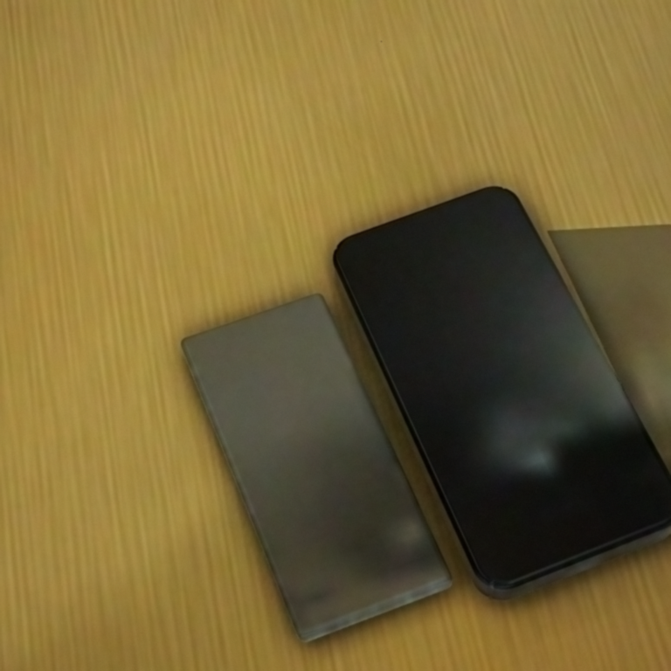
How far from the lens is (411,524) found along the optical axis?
1.269ft

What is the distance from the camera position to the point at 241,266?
17.15 inches

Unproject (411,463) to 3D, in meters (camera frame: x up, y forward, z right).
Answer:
(-0.036, 0.403, 0.021)

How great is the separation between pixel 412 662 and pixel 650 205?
15.8cm

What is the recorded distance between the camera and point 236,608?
1.269ft

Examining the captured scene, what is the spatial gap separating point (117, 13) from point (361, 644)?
0.23 m

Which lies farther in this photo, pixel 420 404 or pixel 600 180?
pixel 600 180

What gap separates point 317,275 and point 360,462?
0.07 metres

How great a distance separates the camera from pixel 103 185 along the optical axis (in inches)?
17.80

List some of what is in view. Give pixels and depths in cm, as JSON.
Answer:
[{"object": "phone", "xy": [481, 347], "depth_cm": 40.5}]

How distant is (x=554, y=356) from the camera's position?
402mm

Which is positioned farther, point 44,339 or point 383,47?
point 383,47

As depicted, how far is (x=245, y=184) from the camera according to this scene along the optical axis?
449 mm

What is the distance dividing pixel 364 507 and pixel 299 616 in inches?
1.36

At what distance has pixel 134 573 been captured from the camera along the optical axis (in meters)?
0.39

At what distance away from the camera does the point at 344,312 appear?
426 millimetres

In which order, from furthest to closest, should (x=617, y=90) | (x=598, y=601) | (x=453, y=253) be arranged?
(x=617, y=90), (x=453, y=253), (x=598, y=601)

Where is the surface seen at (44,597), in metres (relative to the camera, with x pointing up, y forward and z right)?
(-0.071, 0.392, -0.079)
